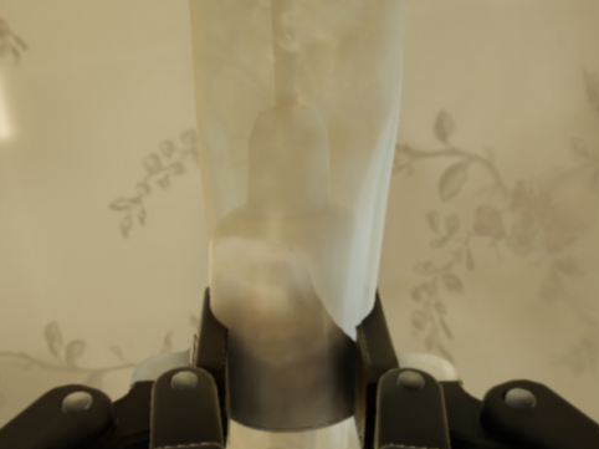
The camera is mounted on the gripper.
What depth does the camera see point (193, 378) at (cm)?
12.2
How far does the camera sit from point (178, 432) (cm)?
10.9
is point (271, 304) closer than 30 centimetres to the camera
(yes/no)
Yes.
